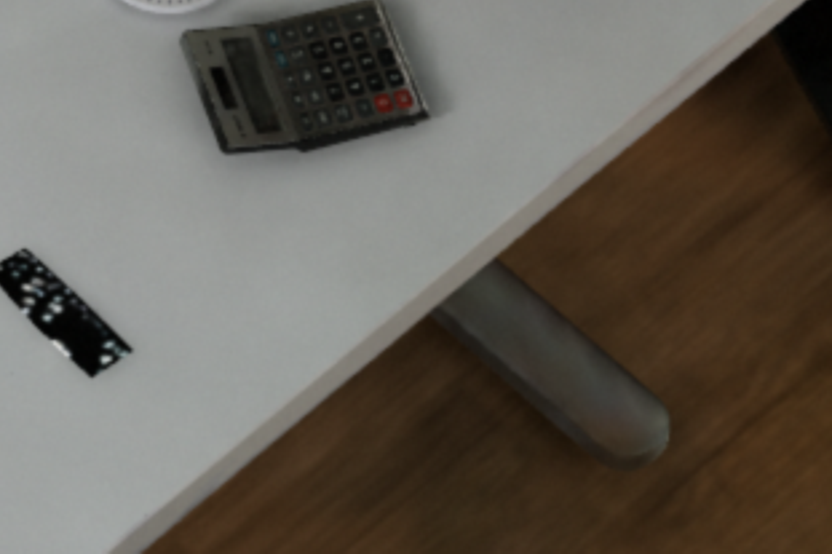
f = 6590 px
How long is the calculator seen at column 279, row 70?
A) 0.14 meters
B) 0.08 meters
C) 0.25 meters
A)
